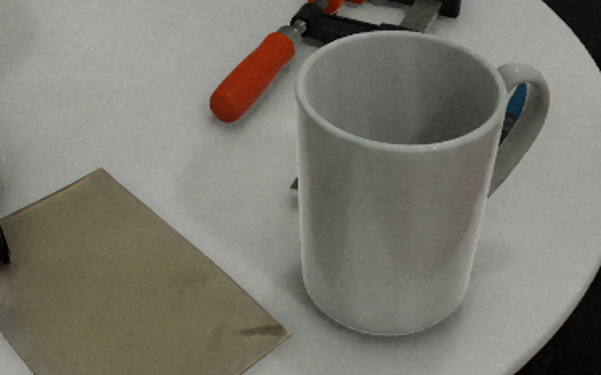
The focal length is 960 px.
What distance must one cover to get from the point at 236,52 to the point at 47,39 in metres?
0.13

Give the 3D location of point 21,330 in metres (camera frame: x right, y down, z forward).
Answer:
(-0.136, 0.070, 0.465)

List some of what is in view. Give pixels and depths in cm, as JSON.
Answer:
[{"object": "tan rectangular sheet", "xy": [141, 306], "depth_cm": 47.7}, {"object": "white mug", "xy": [412, 119], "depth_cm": 47.3}]

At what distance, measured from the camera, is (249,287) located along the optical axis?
0.49 m

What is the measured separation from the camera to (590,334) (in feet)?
4.67

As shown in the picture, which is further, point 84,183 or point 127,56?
point 127,56

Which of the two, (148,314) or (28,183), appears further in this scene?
(28,183)

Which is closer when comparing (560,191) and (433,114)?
(433,114)

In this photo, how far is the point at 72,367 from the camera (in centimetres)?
44.8

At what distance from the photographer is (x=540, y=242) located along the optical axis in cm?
51.4

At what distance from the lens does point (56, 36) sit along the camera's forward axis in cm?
67.1

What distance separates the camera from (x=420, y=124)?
0.47 metres

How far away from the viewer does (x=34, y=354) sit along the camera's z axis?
454mm

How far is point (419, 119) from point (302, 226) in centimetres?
7.9

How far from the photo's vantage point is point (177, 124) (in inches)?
23.37

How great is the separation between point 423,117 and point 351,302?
3.84 inches

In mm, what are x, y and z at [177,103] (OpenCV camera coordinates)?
(-79, -54, 610)
